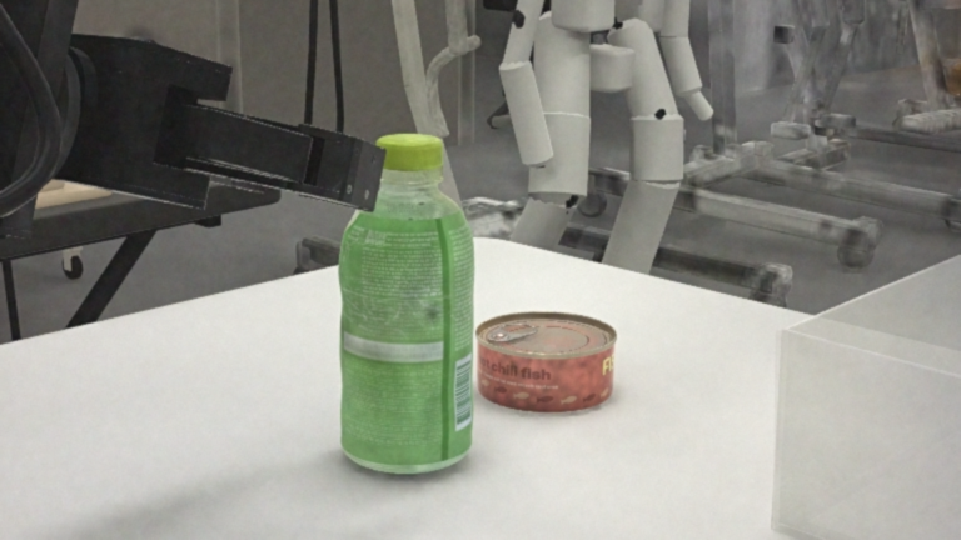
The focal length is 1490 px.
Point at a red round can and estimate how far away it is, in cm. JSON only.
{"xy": [573, 360], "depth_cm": 76.1}
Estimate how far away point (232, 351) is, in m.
0.86
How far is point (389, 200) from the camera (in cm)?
66.7
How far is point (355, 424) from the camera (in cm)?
68.6
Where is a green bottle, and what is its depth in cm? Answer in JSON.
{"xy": [387, 401], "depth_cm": 67.4}
